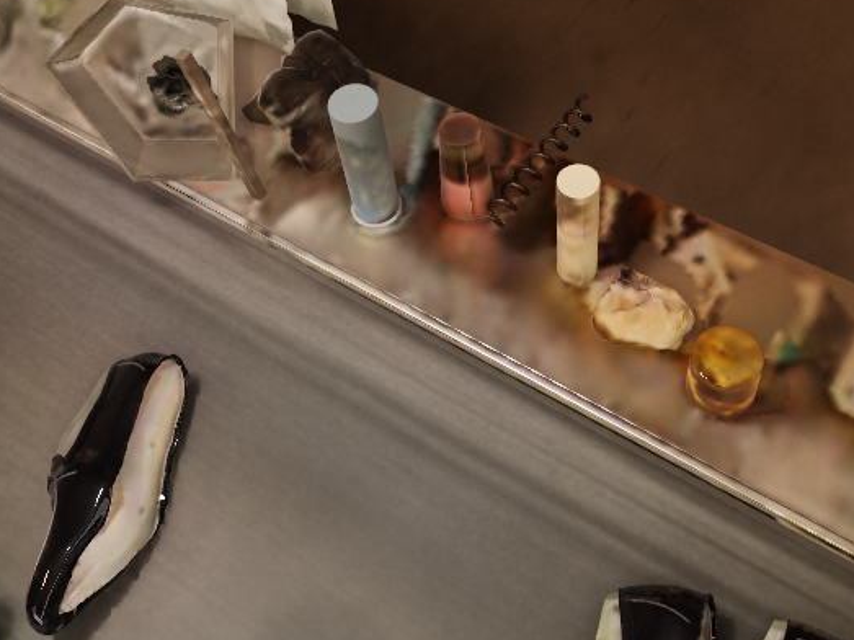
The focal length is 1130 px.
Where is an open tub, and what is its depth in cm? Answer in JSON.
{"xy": [141, 137], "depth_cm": 132.8}
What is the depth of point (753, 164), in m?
2.100
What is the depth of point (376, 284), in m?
1.178
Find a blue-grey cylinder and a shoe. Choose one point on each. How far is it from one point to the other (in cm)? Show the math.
Blue-grey cylinder: pixel (371, 177), depth ≈ 115.0 cm
Shoe: pixel (141, 405), depth ≈ 106.4 cm
Offset across the image ≈ 30.5 cm
Depth offset = 115.0 − 106.4 = 8.6 cm
Straight-line distance = √(offset across the image² + depth offset²) = √(30.5² + 8.6²) = 31.7 cm
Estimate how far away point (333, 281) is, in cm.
119.4
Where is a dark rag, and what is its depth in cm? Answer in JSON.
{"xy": [301, 79], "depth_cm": 125.5}
